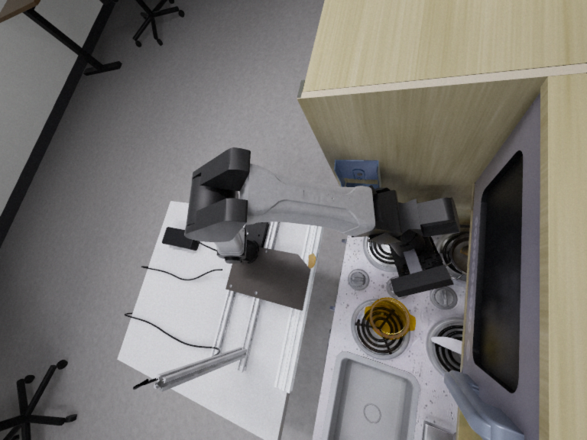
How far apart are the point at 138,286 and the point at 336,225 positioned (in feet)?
6.049

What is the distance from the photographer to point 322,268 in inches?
50.92

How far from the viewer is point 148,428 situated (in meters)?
1.399

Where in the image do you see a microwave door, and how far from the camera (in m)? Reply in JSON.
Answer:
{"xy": [492, 402], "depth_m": 0.232}

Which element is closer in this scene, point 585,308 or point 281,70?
point 585,308

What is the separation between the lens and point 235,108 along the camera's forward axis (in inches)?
73.73

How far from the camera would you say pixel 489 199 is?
0.333 m

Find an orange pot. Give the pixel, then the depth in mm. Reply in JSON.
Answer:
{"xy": [381, 312], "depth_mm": 581}

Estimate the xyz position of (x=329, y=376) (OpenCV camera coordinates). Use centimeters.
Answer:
(8.8, 38.2, 60.1)

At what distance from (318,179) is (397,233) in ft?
3.643

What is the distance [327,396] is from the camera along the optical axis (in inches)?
23.31

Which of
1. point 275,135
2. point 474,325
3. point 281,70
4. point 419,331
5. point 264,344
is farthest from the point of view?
point 281,70

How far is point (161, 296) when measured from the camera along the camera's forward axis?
79.5 cm

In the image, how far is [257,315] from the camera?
655 mm

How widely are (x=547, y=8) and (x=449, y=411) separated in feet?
2.141

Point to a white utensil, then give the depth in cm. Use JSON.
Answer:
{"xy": [443, 341], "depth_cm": 52.3}

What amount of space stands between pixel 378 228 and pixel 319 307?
1.001 meters

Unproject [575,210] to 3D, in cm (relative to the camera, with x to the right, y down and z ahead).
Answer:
(19.7, -0.7, 17.3)

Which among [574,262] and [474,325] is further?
[474,325]

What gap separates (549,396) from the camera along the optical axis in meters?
0.153
